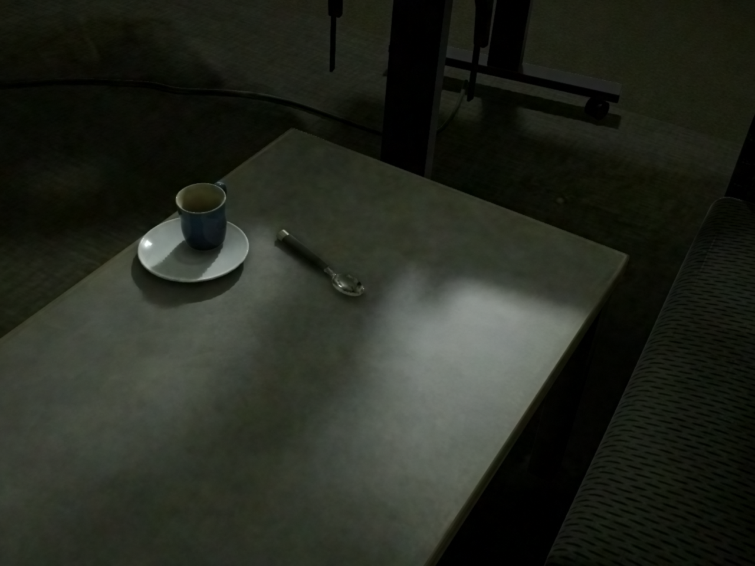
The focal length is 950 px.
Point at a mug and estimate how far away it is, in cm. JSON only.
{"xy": [200, 226], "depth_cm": 119.2}
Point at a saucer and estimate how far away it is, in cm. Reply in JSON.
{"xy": [163, 253], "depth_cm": 121.8}
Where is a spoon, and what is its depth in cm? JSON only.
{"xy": [341, 285], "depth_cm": 120.1}
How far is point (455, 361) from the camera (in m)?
1.112
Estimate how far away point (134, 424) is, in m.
1.006
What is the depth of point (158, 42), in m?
2.645
